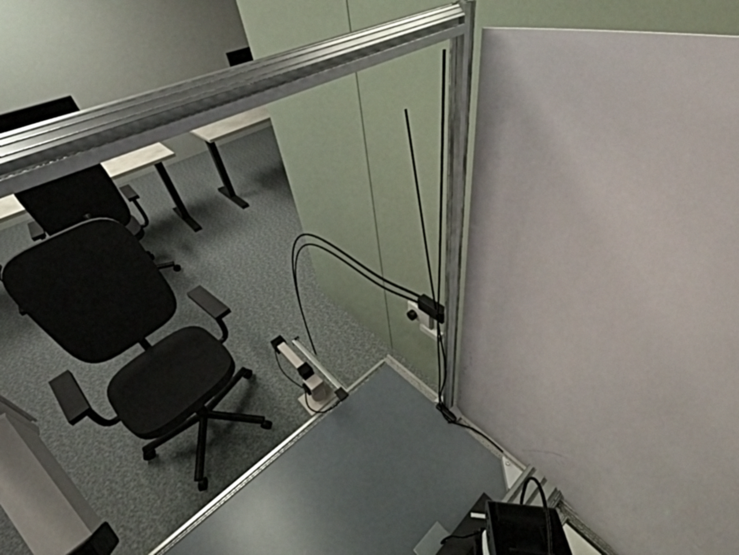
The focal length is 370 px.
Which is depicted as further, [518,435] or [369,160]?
[369,160]

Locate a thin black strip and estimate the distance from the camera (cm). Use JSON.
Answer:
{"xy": [443, 56], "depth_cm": 49.0}

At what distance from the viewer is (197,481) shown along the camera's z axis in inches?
66.33

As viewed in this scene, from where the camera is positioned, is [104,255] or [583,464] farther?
[104,255]

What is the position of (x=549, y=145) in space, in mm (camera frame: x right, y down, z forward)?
(234, -171, 482)

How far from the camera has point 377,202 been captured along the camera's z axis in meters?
1.51

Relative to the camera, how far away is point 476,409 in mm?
1008

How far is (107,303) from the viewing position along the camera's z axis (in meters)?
1.56

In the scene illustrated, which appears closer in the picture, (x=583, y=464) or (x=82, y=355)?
(x=583, y=464)

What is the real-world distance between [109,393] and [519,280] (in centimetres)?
175.7

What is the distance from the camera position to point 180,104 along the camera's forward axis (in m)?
0.29

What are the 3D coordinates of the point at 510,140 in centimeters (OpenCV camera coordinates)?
(19.8, -19.2, 51.8)

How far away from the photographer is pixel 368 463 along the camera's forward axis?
99.9 centimetres

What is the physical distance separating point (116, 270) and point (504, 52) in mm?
1663

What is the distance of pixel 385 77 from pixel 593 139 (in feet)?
2.79

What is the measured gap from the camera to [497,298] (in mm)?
709

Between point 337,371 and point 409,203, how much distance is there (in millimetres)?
1153

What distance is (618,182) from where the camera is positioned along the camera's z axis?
1.439 ft
